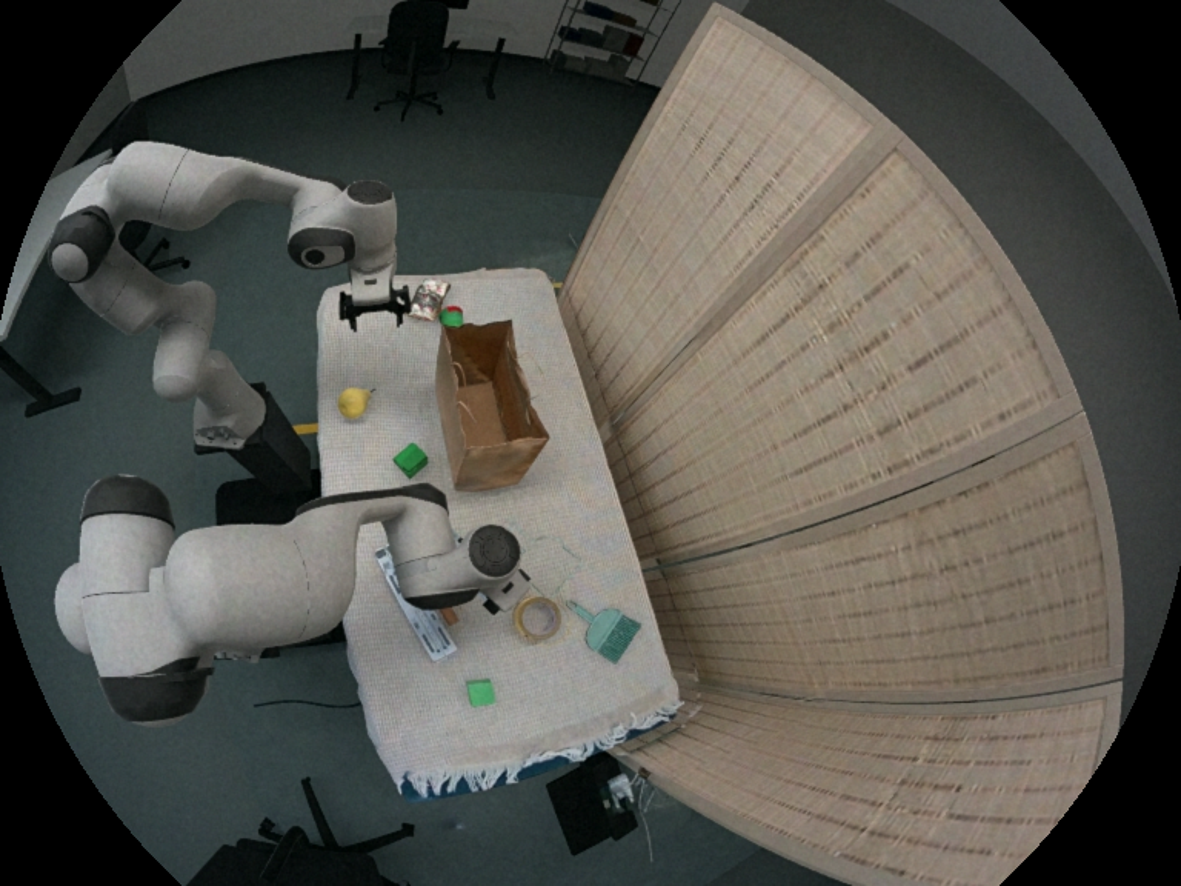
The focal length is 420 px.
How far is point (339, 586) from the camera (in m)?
0.311
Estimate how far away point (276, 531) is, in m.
0.278
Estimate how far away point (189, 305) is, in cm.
46.8
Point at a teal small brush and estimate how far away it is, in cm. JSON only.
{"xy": [600, 632], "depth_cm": 92.2}
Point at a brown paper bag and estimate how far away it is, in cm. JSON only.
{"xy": [483, 386], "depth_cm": 106.7}
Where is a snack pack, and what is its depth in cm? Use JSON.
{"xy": [437, 289], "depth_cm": 109.7}
